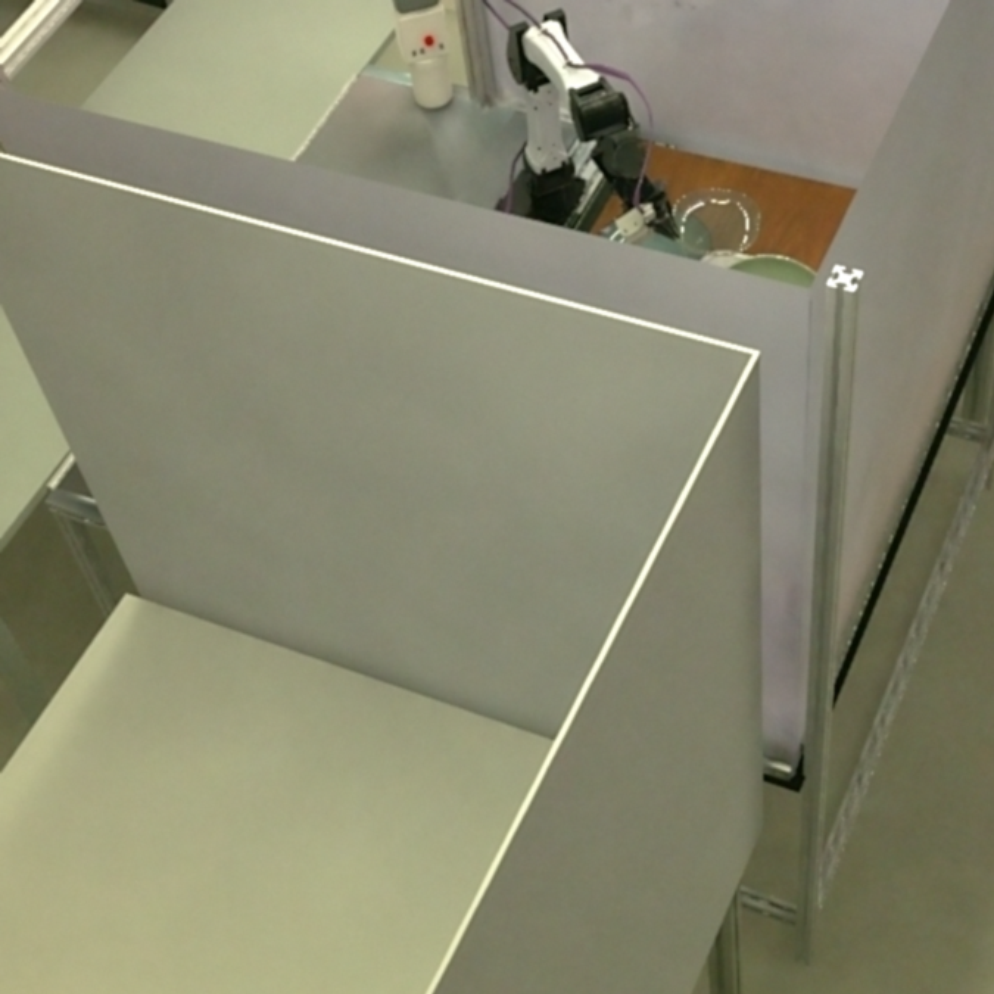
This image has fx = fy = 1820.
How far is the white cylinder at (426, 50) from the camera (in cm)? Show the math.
Physical size ≈ 9.4 cm
Endpoints: (402, 55), (450, 47)
Apparent size = sqrt((450 - 402)^2 + (55 - 47)^2) = 49 px
Depth = focal length * physical size / apparent size = 1820 * 9.4 / 49 = 349.1 cm
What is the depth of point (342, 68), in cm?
374.7
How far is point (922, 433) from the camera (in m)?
2.975
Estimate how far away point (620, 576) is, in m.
2.279
